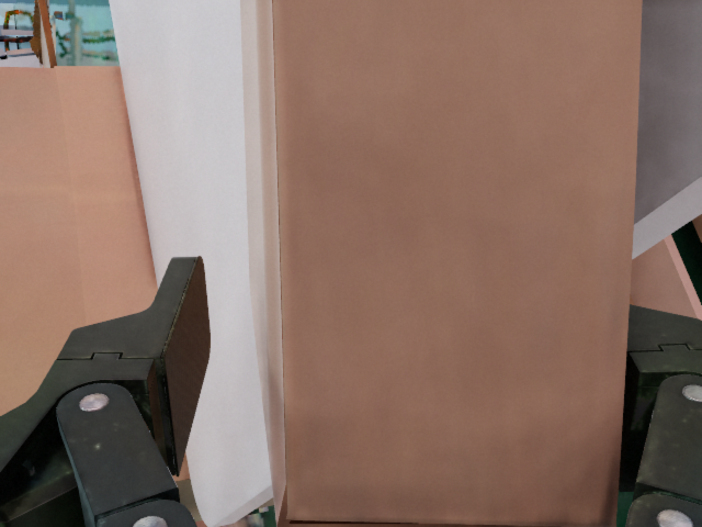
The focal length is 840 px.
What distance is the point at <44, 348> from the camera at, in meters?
about 0.671 m
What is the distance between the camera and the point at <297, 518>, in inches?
about 4.7 in
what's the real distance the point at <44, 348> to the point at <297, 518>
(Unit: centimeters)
about 60.1 cm
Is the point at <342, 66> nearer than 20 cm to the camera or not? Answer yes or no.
yes
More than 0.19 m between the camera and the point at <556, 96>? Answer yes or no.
no
